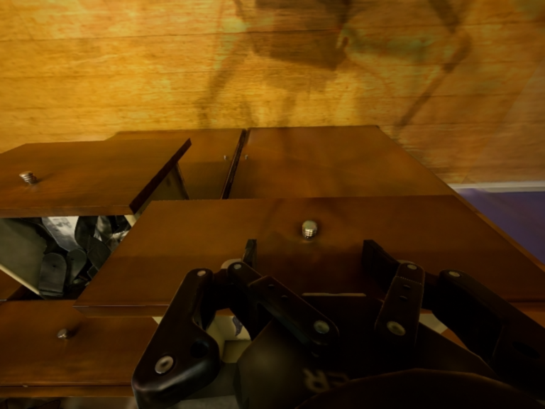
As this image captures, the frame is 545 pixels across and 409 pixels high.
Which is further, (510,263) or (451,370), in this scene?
(510,263)

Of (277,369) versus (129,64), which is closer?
(277,369)

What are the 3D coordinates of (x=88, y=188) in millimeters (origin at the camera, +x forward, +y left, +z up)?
(276, 251, 22)

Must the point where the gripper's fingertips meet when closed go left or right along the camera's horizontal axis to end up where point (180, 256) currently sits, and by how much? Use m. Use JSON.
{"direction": "left", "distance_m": 0.108}

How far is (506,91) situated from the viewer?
39.92 inches

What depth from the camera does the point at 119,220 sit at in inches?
14.62

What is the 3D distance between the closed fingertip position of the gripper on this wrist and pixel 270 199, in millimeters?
81

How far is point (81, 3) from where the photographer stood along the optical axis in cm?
81.6

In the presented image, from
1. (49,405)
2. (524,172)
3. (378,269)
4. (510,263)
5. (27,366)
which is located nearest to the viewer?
(378,269)

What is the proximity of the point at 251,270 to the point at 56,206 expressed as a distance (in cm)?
28.9

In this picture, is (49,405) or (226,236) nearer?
(226,236)

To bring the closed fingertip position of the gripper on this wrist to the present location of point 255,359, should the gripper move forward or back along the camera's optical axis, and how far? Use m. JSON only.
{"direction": "back", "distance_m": 0.106}

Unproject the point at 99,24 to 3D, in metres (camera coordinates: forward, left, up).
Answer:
(0.856, 0.730, 0.760)

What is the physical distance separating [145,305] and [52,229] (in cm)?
41.8

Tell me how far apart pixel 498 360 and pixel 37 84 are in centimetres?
166.9

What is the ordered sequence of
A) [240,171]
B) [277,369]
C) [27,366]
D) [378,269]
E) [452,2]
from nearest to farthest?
[277,369]
[378,269]
[27,366]
[240,171]
[452,2]

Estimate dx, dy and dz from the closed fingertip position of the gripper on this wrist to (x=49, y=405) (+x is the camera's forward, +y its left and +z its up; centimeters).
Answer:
(11.2, 34.1, -24.7)

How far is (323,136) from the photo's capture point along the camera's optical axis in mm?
1007

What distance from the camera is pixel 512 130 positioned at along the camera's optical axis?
1133mm

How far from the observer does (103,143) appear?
1.341 feet

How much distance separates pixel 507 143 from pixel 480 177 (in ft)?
0.74

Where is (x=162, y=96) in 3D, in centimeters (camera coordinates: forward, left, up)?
(102.8, 56.0, 54.6)

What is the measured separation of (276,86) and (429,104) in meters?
0.80

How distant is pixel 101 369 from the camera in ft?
0.99

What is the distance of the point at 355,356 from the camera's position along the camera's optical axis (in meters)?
0.07

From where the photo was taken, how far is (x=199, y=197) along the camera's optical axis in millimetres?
632

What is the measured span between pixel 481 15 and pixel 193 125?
137.4cm
